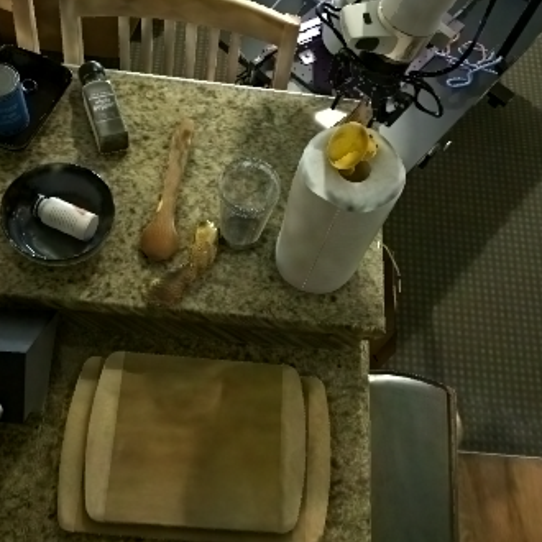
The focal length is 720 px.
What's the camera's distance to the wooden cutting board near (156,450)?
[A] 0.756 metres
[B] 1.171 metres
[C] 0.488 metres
B
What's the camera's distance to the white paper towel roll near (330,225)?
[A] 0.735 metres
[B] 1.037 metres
B
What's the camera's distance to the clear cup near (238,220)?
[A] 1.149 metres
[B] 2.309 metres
A
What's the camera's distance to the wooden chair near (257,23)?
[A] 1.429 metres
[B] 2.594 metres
A
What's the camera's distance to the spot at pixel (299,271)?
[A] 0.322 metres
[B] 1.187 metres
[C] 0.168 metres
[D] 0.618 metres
B
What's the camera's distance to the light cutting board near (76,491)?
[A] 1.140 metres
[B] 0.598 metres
A
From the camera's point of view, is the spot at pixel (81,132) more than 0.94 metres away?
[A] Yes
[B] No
A
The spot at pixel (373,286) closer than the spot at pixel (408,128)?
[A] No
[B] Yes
B
